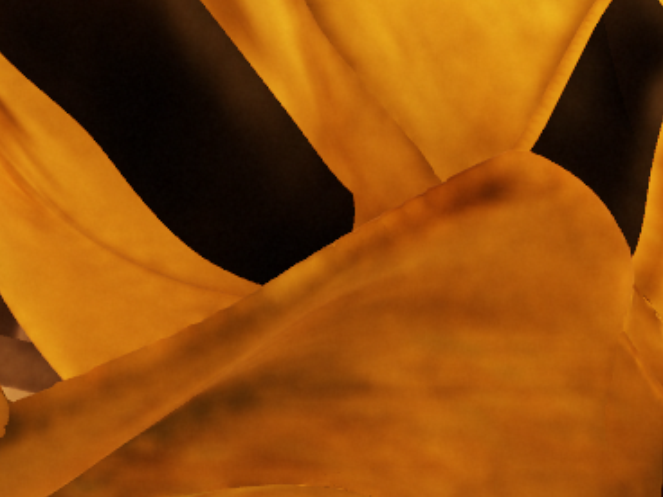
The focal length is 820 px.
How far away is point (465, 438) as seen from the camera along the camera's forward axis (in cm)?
8.8

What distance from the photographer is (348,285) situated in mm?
72

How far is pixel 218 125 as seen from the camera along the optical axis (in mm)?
104

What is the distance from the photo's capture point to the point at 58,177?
0.331 feet

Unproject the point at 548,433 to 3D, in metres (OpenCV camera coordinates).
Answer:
(0.024, 0.020, 0.086)

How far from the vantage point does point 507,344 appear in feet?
0.280

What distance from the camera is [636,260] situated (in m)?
0.097

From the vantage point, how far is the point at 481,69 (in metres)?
0.110

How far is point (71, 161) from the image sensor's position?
0.326ft

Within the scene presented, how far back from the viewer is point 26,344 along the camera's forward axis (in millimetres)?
130
